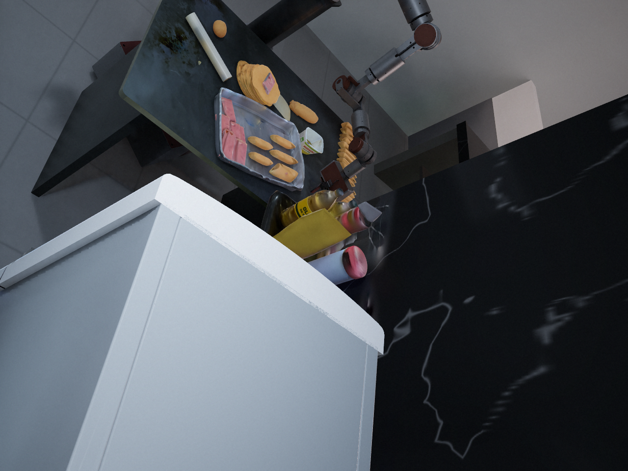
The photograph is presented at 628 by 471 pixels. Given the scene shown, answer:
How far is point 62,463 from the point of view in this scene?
0.69 metres

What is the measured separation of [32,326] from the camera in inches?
39.23

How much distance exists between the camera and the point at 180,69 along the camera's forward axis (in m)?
2.21

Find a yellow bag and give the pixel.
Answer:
[318,236]

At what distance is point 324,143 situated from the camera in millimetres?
2843

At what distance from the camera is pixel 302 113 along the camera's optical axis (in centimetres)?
272.4

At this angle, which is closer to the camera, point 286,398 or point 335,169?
point 286,398

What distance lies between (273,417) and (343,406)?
0.619ft

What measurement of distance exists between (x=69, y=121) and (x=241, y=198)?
1.00m

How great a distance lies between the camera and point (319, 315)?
1.12m

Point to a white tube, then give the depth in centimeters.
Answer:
[206,41], 232.4 centimeters

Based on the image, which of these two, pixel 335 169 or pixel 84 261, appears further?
pixel 335 169

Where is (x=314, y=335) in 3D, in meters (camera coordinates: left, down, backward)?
(0.000, 0.186, -1.094)

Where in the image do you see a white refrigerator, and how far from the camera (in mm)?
(230, 227), 1009 mm

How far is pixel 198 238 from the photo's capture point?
944 mm

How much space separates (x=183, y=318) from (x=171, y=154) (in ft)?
7.82

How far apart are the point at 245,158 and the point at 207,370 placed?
1.52m

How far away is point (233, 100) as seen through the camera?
93.89 inches

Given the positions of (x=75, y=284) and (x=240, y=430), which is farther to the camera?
(x=75, y=284)

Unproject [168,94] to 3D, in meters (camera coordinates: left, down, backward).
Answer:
(0.526, -0.510, -2.124)
